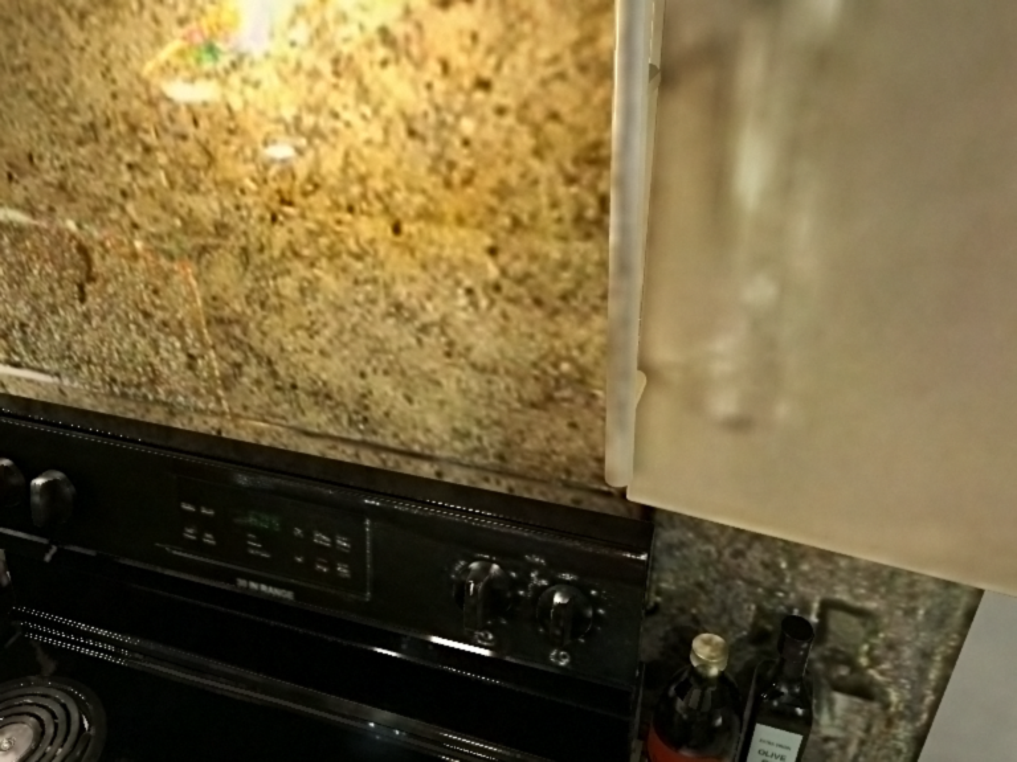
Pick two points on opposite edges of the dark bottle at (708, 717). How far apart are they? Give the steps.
Real span: about 7.9 cm
Edge pixels: (653, 709), (742, 723)
Span in pixels = sqrt((742 - 653)^2 + (723 - 709)^2) = 90 px
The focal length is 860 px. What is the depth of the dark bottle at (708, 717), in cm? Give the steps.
Depth = focal length * real span / span in pixels = 860 * 7.9 / 90 = 75.5 cm
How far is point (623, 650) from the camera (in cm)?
74.8
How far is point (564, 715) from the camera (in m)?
0.829
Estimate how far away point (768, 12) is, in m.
0.273
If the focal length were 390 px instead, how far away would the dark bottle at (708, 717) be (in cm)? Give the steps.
Depth = focal length * real span / span in pixels = 390 * 7.9 / 90 = 34.2 cm
